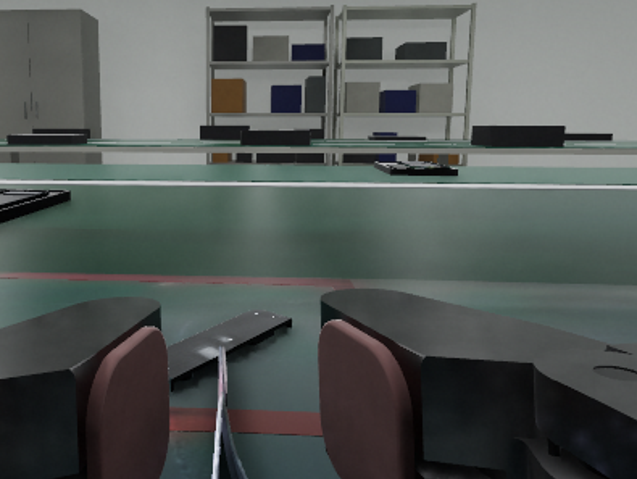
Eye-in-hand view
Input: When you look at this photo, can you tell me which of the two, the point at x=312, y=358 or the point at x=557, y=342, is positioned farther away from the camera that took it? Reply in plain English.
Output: Measured from the camera, the farther of the point at x=312, y=358 and the point at x=557, y=342 is the point at x=312, y=358.
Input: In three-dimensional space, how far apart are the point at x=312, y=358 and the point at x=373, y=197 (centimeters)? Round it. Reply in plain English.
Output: Measured point to point, the point at x=312, y=358 and the point at x=373, y=197 are 52 centimetres apart.
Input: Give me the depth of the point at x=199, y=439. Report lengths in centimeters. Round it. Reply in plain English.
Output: From the viewpoint of this photo, the point at x=199, y=439 is 15 centimetres away.
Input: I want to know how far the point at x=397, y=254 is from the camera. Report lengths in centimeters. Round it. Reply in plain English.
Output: As far as I can tell, the point at x=397, y=254 is 40 centimetres from the camera.
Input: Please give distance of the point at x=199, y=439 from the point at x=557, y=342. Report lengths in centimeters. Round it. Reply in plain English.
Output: In the real scene, the point at x=199, y=439 and the point at x=557, y=342 are separated by 11 centimetres, point to point.
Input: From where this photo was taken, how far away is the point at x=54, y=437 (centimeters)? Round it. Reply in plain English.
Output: The distance from the camera to the point at x=54, y=437 is 7 centimetres.
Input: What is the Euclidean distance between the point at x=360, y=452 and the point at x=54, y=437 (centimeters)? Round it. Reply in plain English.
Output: A string stretched from the point at x=360, y=452 to the point at x=54, y=437 would measure 5 centimetres.
